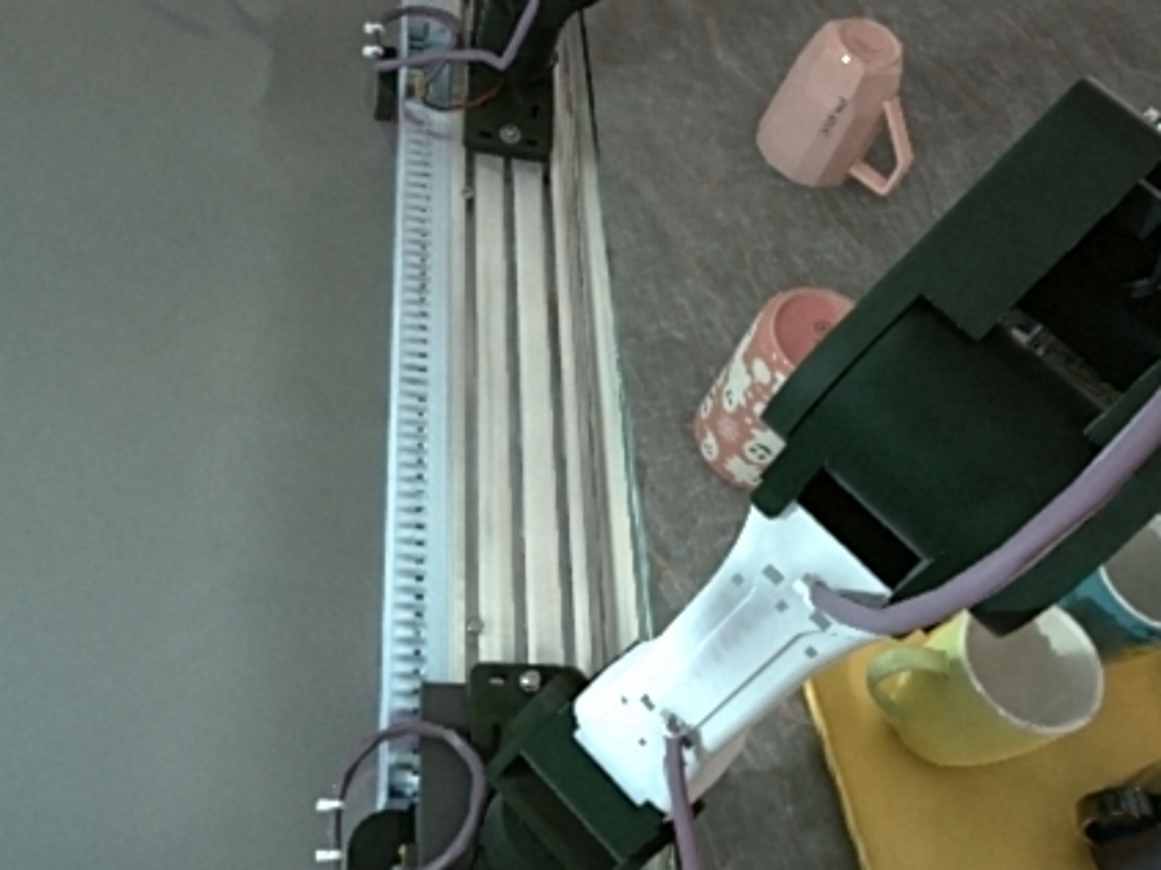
* **required jaw opening for the pink mug at (818, 100):** 0.095 m
* **viewer distance to the pink mug at (818, 100):** 0.877 m
* **the yellow-green mug at (1035, 706) camera range:** 0.672 m
